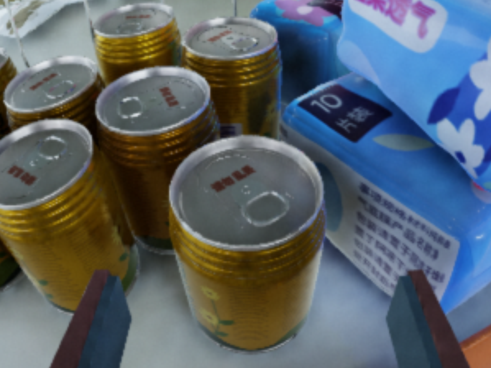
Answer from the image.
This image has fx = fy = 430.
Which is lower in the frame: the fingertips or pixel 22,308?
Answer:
Pixel 22,308.
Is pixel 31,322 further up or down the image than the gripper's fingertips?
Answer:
Down.
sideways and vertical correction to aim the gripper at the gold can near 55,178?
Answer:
86 millimetres to the left and 2 millimetres up.
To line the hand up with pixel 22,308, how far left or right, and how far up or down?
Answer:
137 millimetres to the left and 88 millimetres down.
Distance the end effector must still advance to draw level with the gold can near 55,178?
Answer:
49 millimetres.
